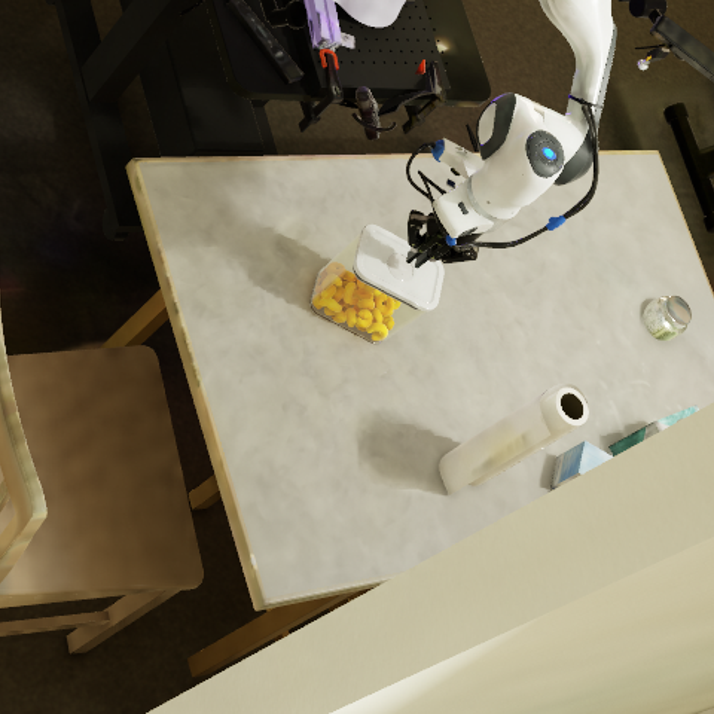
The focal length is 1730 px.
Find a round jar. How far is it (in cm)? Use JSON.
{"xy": [650, 319], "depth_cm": 325.3}
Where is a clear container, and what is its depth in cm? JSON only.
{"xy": [375, 313], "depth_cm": 281.8}
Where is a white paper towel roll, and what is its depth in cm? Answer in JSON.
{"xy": [479, 466], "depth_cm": 278.6}
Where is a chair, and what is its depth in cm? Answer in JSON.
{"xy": [33, 513], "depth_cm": 230.1}
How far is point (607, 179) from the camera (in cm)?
338.4
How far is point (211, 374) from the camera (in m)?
2.704
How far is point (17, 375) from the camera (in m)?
2.872
